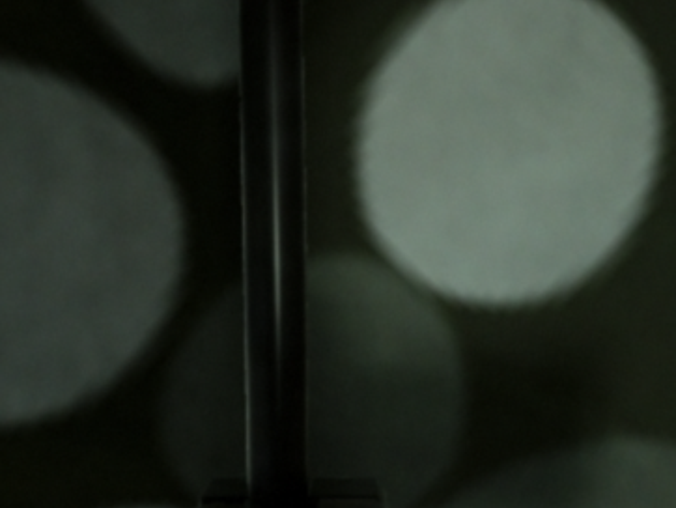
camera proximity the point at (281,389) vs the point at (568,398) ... the point at (281,389)
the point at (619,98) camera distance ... 4.5 inches
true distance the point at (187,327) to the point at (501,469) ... 2.1 inches
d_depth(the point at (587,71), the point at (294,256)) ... 1.8 inches
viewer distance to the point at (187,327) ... 4.4 inches
